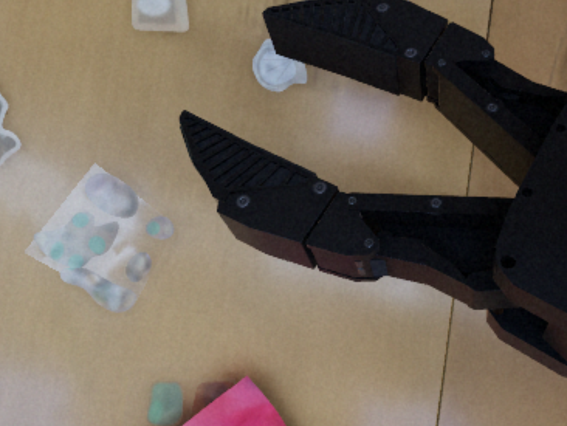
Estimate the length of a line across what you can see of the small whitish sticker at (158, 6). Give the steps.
True size ~ 3.4 cm
Opposite edges: (132, 6), (187, 6)
Apparent size = 187 - 132 = 55 px
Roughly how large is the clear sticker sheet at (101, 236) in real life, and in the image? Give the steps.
True size ~ 6.6 cm
Opposite edges: (58, 208), (152, 270)
Apparent size = sqrt((152 - 58)**2 + (270 - 208)**2) = 113 px
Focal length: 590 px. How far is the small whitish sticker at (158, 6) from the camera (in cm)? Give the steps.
Distance = focal length * true size / apparent size = 590 * 3.4 / 55 = 36.5 cm
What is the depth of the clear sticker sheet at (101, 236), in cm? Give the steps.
Distance = focal length * true size / apparent size = 590 * 6.6 / 113 = 34.5 cm
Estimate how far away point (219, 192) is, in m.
0.21
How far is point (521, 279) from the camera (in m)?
0.16
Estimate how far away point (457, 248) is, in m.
0.19
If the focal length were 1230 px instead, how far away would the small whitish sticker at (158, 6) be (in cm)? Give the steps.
Distance = focal length * true size / apparent size = 1230 * 3.4 / 55 = 76.0 cm
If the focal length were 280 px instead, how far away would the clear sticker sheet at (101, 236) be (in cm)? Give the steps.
Distance = focal length * true size / apparent size = 280 * 6.6 / 113 = 16.4 cm
